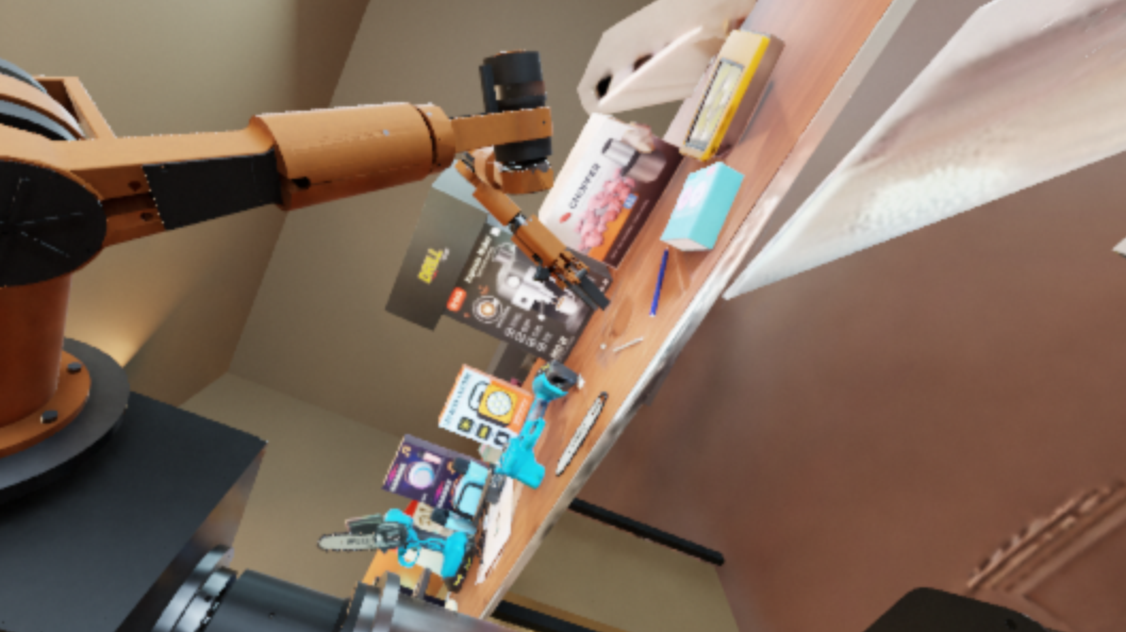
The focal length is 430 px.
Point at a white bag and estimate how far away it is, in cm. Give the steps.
Location: (690, 20)
Edge pixels: (658, 0), (702, 76)
Apparent span = √((702 − 658)² + (76 − 0)²) = 88 px
Real span ≈ 20.9 cm
Depth = focal length × real span ÷ apparent span = 430 × 20.9 ÷ 88 = 102.1 cm
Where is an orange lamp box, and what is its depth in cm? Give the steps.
Location: (471, 413)
Edge pixels: (473, 438), (498, 378)
Apparent span = √((498 − 473)² + (438 − 378)²) = 65 px
Real span ≈ 16.8 cm
Depth = focal length × real span ÷ apparent span = 430 × 16.8 ÷ 65 = 111.1 cm
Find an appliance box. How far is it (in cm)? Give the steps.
Location: (601, 190)
Edge pixels: (571, 248), (645, 125)
Apparent span = √((645 − 571)² + (248 − 125)²) = 144 px
Real span ≈ 30.8 cm
Depth = focal length × real span ÷ apparent span = 430 × 30.8 ÷ 144 = 92.0 cm
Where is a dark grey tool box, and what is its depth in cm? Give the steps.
Location: (441, 237)
Edge pixels: (413, 232), (467, 256)
Apparent span = √((467 − 413)² + (256 − 232)²) = 59 px
Real span ≈ 12.9 cm
Depth = focal length × real span ÷ apparent span = 430 × 12.9 ÷ 59 = 94.0 cm
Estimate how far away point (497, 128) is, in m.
0.416
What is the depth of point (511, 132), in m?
0.429
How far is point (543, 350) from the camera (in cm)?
106.9
